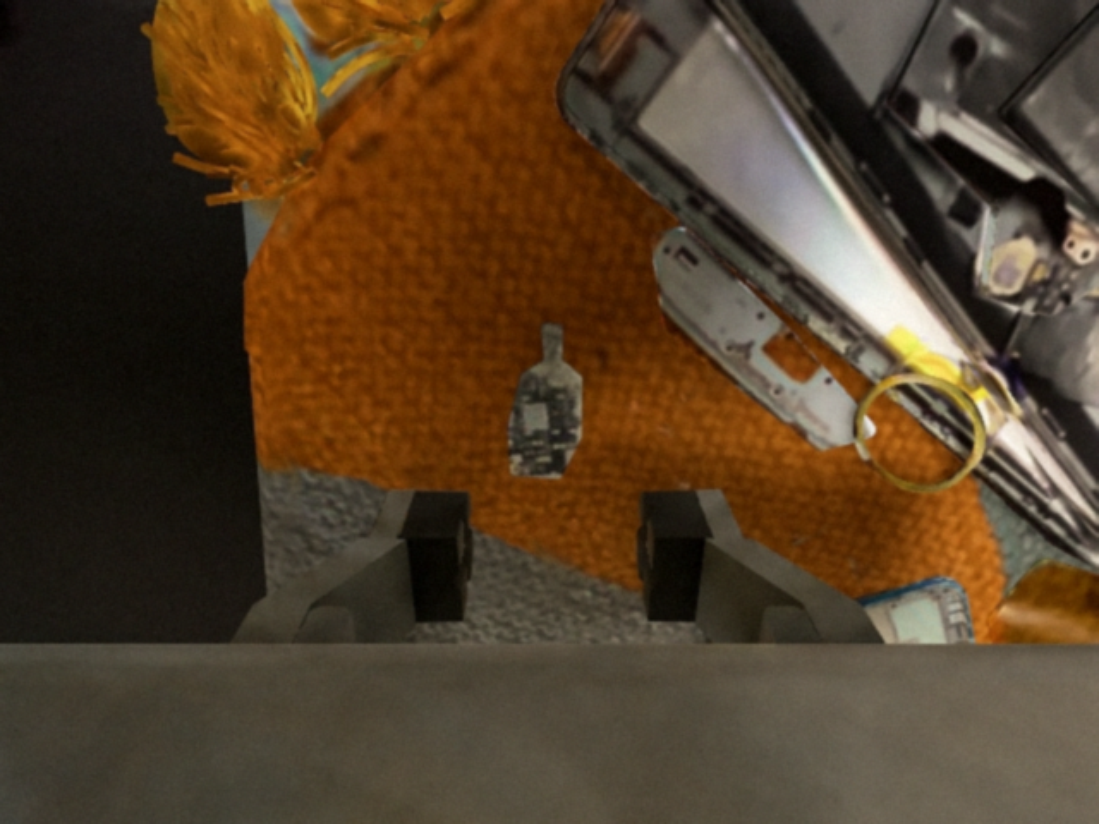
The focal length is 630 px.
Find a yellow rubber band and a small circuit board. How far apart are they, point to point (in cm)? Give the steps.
Yellow rubber band: at (971, 407), depth ≈ 13.2 cm
Small circuit board: at (536, 452), depth ≈ 14.6 cm
Difference across the image ≈ 9.1 cm
Depth difference = 14.6 - 13.2 = 1.4 cm
Total distance = √(difference across the image² + depth difference²) = √(9.1² + 1.4²) = 9.2 cm
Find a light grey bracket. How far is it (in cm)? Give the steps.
Position in the image: (740, 349)
Edge pixels: (719, 373), (775, 315)
Size in pixels = √((775 - 719)² + (373 - 315)²) = 81 px
Real size ≈ 1.7 cm
Depth = focal length · real size / size in pixels = 630 · 1.7 / 81 = 13.2 cm
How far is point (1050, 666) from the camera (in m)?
0.07
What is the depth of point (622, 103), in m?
0.11
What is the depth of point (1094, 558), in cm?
15.6
